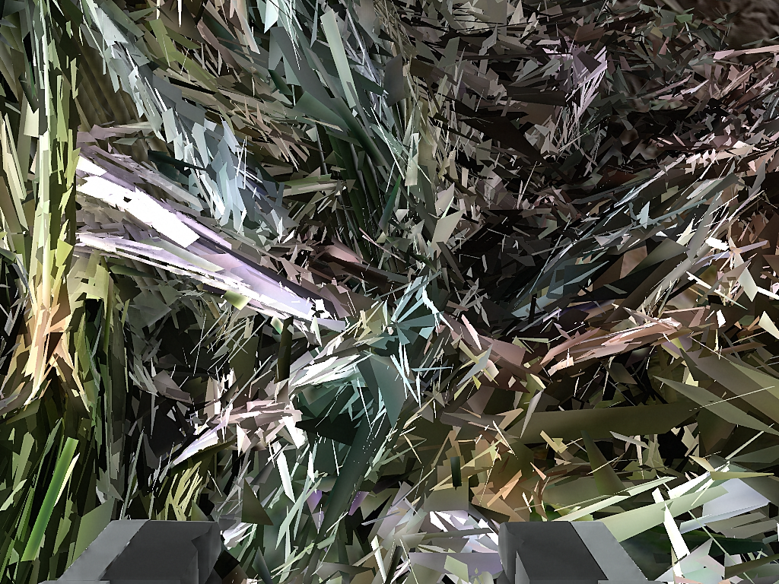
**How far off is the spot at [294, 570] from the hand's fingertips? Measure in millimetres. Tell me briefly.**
Approximately 292 mm.

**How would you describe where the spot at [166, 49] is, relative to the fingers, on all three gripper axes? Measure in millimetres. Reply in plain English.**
136 mm left, 167 mm up and 316 mm forward in the gripper frame.

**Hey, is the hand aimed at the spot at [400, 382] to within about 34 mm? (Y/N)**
N.

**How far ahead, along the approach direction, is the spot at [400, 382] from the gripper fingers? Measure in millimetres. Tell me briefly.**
Still 316 mm.

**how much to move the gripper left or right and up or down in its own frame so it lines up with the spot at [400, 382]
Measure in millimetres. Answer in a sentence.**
To center the spot at [400, 382] on the tool axis, the gripper moves 19 mm right and 58 mm down.

